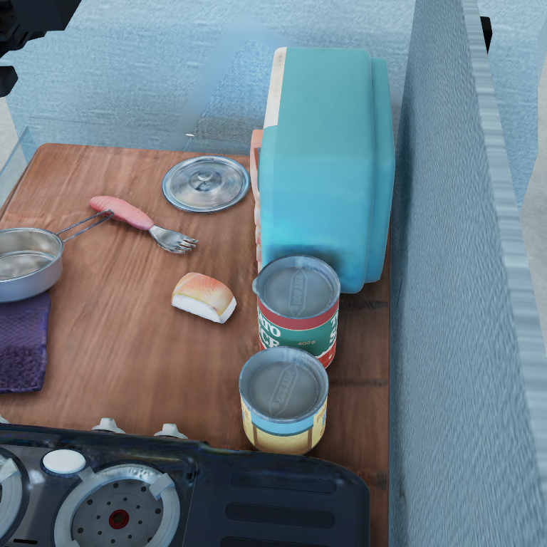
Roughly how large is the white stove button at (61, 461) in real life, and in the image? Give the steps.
True span ~ 3.0 cm
Edges: (42, 461), (85, 461)
Span in pixels = 85 - 42 = 43 px
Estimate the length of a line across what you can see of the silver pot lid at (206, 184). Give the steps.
True span ~ 9.6 cm
Edges: (161, 184), (250, 184)
Span in pixels = 250 - 161 = 89 px
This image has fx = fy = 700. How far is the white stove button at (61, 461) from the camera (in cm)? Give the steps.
Distance from the camera = focal length * true span / span in pixels = 700 * 3.0 / 43 = 48.8 cm
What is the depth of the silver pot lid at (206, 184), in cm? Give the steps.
Distance from the camera = focal length * true span / span in pixels = 700 * 9.6 / 89 = 75.5 cm
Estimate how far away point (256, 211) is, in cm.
58.4
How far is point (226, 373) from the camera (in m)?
0.59
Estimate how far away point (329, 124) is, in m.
0.57
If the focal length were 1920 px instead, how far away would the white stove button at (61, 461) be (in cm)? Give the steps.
Distance from the camera = focal length * true span / span in pixels = 1920 * 3.0 / 43 = 134.0 cm
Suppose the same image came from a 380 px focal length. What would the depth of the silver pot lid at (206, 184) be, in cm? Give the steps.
Distance from the camera = focal length * true span / span in pixels = 380 * 9.6 / 89 = 41.0 cm
